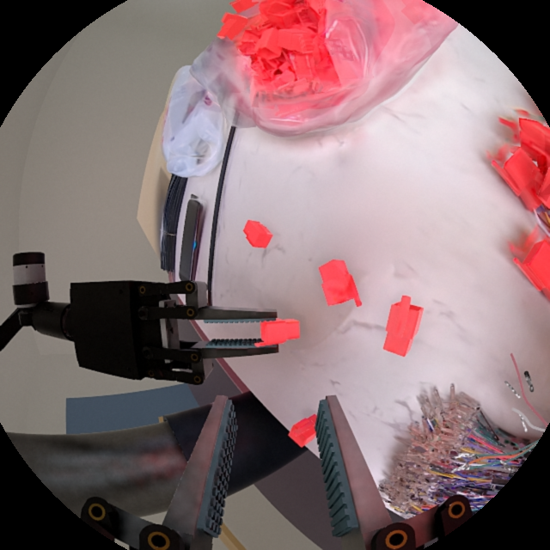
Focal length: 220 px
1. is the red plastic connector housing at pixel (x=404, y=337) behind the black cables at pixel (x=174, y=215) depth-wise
No.
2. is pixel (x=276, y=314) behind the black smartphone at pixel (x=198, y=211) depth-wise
No.
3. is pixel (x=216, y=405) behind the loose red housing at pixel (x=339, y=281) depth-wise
No.
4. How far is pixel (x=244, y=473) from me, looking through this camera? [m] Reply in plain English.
In camera coordinates, pixel (x=244, y=473) has a depth of 0.194 metres.
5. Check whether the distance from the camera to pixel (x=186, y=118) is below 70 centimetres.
Yes.
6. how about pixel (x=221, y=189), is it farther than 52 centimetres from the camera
No.
